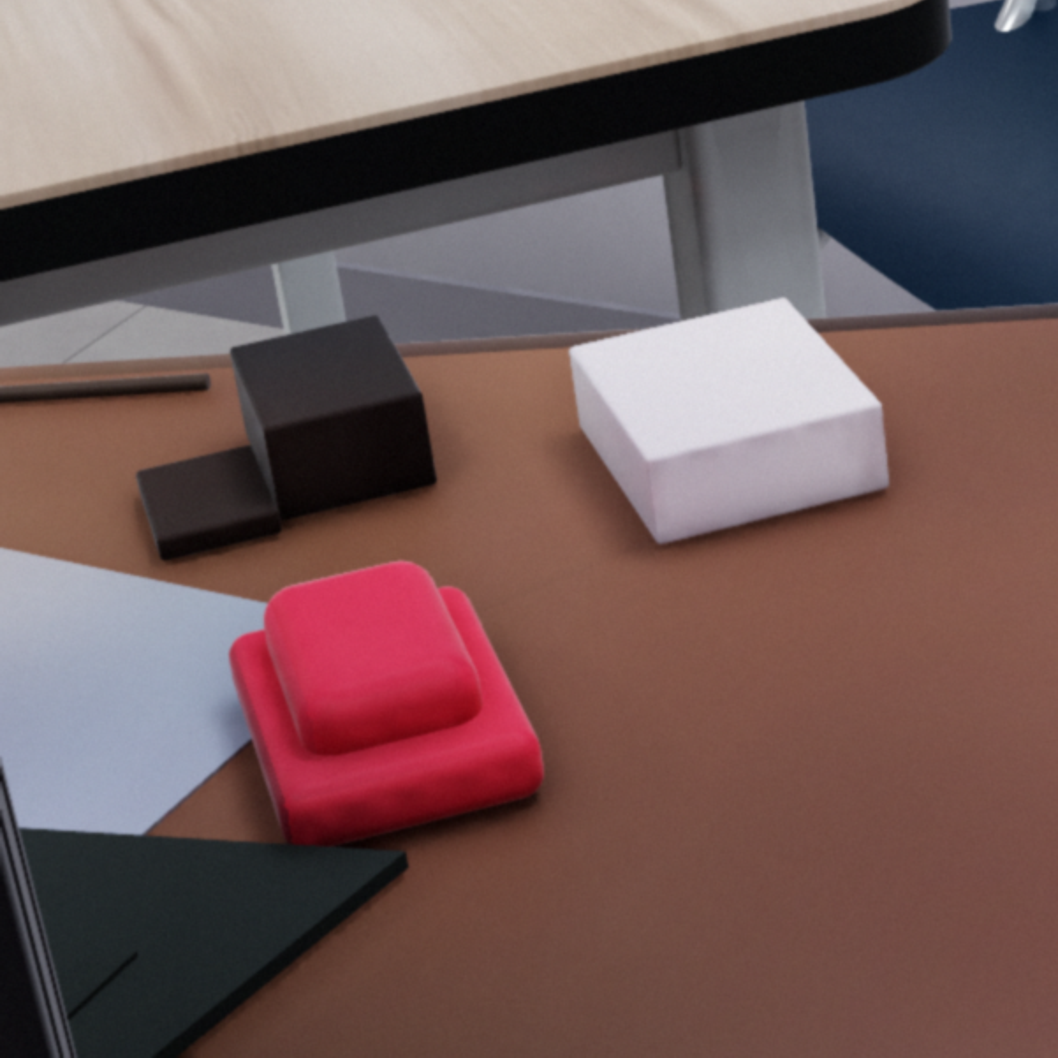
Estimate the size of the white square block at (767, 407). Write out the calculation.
Actual size ≈ 5.5 cm
Edges: (596, 450), (864, 383)
Size in the image = √((864 − 596)² + (450 − 383)²) = 276 px
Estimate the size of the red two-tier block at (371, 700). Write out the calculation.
Actual size ≈ 4.2 cm
Edges: (250, 731), (503, 667)
Size in the image = √((503 − 250)² + (731 − 667)²) = 261 px
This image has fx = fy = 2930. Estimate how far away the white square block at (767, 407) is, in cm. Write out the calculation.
Depth = focal length × actual size ÷ size in the image = 2930 × 5.5 ÷ 276 = 58.4 cm
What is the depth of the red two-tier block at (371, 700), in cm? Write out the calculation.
Depth = focal length × actual size ÷ size in the image = 2930 × 4.2 ÷ 261 = 47.1 cm
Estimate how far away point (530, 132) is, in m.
0.838
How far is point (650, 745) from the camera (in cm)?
47.5
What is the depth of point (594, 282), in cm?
238.2
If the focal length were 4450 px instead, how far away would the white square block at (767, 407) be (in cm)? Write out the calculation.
Depth = focal length × actual size ÷ size in the image = 4450 × 5.5 ÷ 276 = 88.7 cm
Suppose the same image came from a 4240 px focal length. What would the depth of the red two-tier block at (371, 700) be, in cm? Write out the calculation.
Depth = focal length × actual size ÷ size in the image = 4240 × 4.2 ÷ 261 = 68.2 cm
